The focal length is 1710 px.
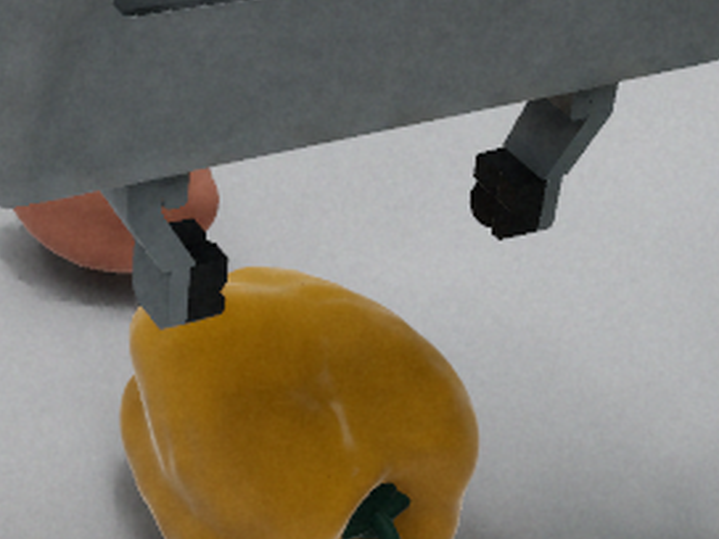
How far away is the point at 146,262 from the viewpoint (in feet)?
1.26

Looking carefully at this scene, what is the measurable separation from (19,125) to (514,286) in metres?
0.28

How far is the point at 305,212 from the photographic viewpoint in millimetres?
598

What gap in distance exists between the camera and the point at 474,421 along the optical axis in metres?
0.42

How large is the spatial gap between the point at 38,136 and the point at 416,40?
8.4 cm

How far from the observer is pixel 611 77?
401 millimetres

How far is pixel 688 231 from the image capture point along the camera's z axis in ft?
2.02

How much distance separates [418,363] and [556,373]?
0.437ft

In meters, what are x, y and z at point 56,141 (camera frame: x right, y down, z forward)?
(-0.057, -0.024, 0.328)

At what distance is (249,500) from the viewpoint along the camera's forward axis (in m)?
0.40

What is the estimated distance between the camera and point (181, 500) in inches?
16.68

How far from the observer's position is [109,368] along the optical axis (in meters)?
0.51

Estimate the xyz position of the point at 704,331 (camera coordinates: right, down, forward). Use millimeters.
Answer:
(115, 21, 564)

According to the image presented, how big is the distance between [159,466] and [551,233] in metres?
0.22
